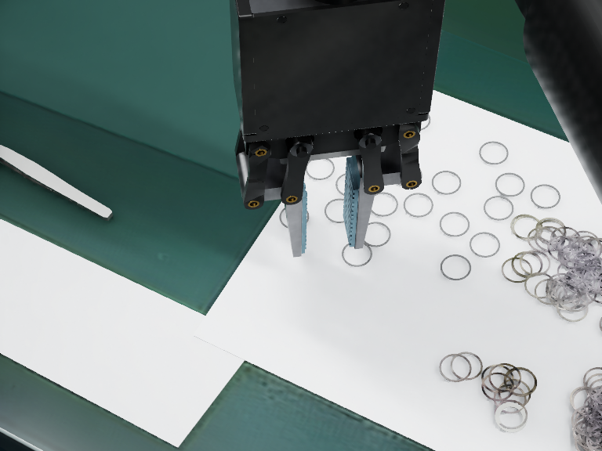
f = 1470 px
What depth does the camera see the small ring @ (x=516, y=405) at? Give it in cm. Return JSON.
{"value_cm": 79.6}
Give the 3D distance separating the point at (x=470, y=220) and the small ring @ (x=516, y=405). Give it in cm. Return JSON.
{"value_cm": 12.6}
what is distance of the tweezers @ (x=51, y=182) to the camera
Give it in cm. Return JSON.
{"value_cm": 89.4}
